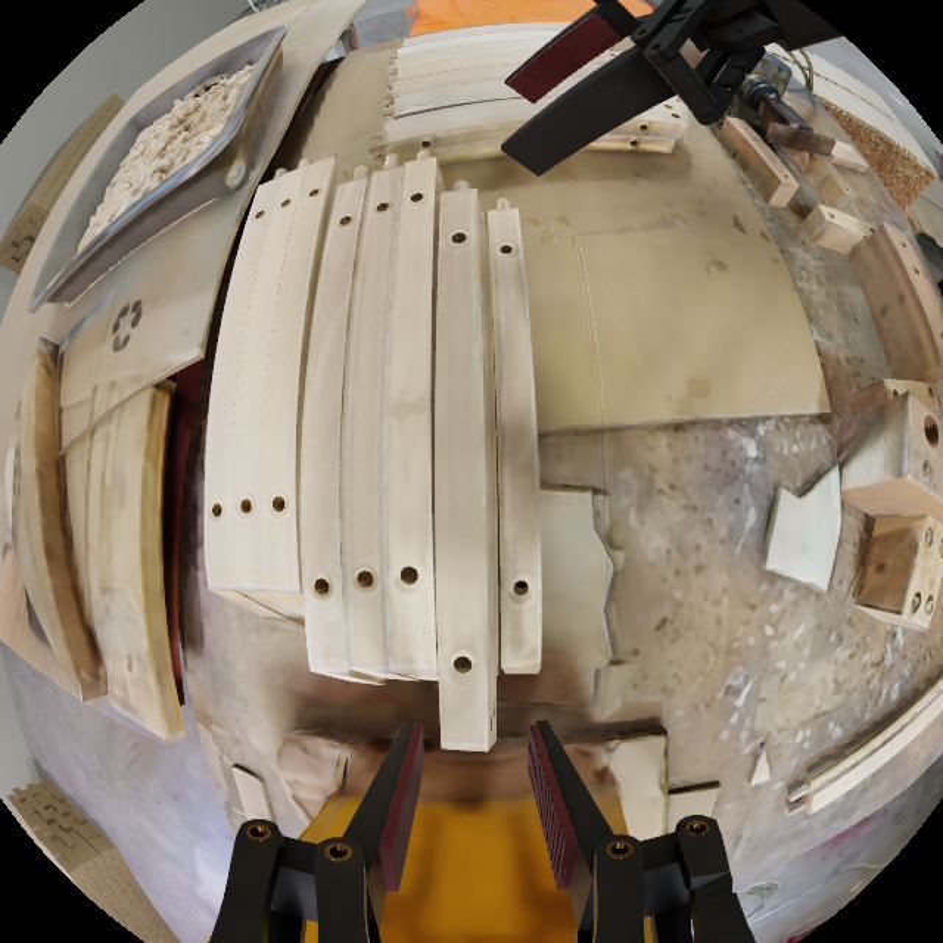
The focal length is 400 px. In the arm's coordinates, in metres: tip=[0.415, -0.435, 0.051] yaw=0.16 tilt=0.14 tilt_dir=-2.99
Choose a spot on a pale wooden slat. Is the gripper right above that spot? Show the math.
Pale wooden slat: pixel (463, 454)
Spot straight below the gripper: (479, 736)
Gap right in the picture ~ -0.006 m
Gap up in the picture ~ 0.118 m
Picture right, in the arm's axes = (cos(yaw), sin(yaw)) = (cos(0.16), sin(0.16)) = (0.987, 0.159)
Picture up, in the arm's axes = (-sin(yaw), cos(yaw)) = (-0.159, 0.987)
Move = gap right * picture right + gap up * picture up = -0.006 * (0.987, 0.159) + 0.118 * (-0.159, 0.987) = (-0.025, 0.116) m
New position = tip + move = (0.415, -0.435) + (-0.025, 0.116) = (0.390, -0.319) m
Length of the move = sqrt((-0.025)**2 + 0.116**2) = 0.119 m
Lined up (within 0.02 m)? 0.119 >= 0.02, so no
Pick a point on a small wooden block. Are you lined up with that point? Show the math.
Small wooden block: pixel (895, 563)
Spot straight below the gripper: (479, 736)
Gap right in the picture ~ 0.297 m
Gap up in the picture ~ 0.046 m
Picture right, in the arm's axes = (cos(yaw), sin(yaw)) = (cos(0.16), sin(0.16)) = (0.987, 0.159)
Picture up, in the arm's axes = (-sin(yaw), cos(yaw)) = (-0.159, 0.987)
Move = gap right * picture right + gap up * picture up = 0.297 * (0.987, 0.159) + 0.046 * (-0.159, 0.987) = (0.286, 0.093) m
New position = tip + move = (0.415, -0.435) + (0.286, 0.093) = (0.701, -0.342) m
Length of the move = sqrt(0.286**2 + 0.093**2) = 0.301 m
Lined up (within 0.02 m)? 0.301 >= 0.02, so no
